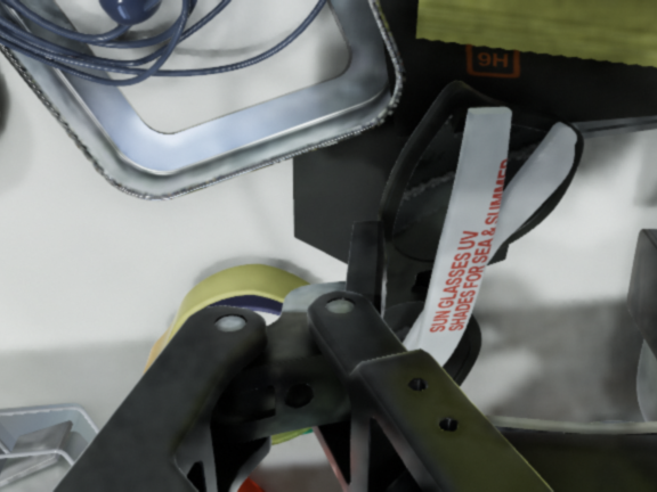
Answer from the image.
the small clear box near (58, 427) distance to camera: 26.2 cm.
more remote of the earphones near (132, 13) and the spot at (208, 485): The earphones near (132, 13).
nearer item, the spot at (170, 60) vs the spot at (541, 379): The spot at (170, 60).
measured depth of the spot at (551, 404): 25.0 cm.
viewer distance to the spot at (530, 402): 25.0 cm.
